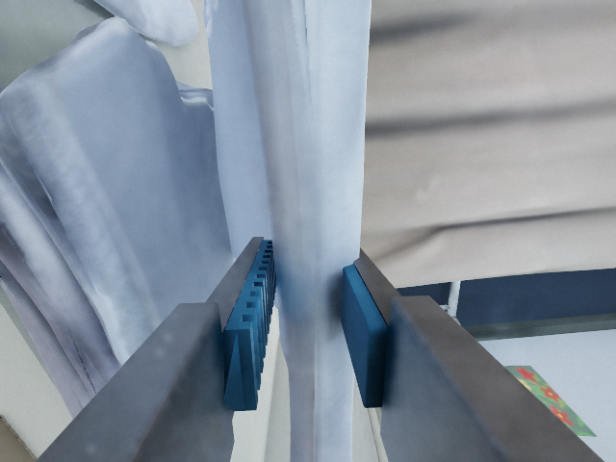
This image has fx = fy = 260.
closer: point (528, 372) or point (326, 300)	point (326, 300)
distance point (292, 278) to point (528, 372)	48 in
Euclidean distance point (141, 44) to point (159, 161)	2 in
